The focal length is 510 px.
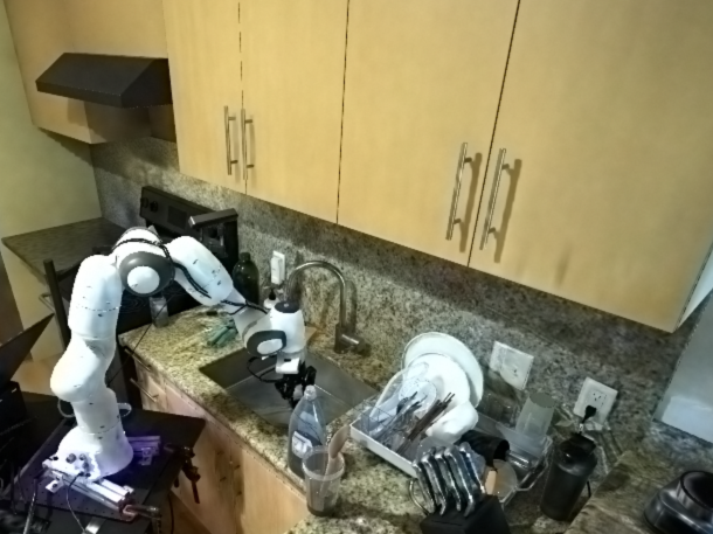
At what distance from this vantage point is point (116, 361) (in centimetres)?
193.9

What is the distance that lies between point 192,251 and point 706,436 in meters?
1.258

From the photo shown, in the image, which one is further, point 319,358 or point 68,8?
point 68,8

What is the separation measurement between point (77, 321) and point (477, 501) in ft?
3.178

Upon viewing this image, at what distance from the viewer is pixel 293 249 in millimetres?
1994

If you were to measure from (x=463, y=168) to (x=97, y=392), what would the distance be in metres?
0.993

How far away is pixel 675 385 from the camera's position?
1251mm

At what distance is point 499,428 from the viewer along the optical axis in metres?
1.470

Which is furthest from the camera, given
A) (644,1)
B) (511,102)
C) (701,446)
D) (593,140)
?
(701,446)

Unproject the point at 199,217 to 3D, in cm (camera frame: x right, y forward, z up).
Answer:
(-50.2, 158.2, 14.9)

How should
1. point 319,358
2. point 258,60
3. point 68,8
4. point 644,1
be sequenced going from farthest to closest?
point 68,8 > point 319,358 > point 258,60 > point 644,1

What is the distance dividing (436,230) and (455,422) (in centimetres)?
50.8

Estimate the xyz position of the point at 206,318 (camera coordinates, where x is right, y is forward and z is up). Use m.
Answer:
(-0.630, 2.038, -0.218)

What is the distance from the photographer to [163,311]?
1920mm

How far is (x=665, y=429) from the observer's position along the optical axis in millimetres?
1267

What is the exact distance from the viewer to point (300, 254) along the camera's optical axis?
1.974 metres

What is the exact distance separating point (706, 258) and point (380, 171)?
0.656 metres

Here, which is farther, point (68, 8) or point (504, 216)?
point (68, 8)

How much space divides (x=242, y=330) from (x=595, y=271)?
2.812 feet

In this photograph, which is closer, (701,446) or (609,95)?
(609,95)

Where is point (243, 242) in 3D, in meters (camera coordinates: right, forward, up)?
(-0.503, 2.205, 0.098)

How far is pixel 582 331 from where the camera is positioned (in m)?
1.342

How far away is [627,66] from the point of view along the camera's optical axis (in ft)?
2.951
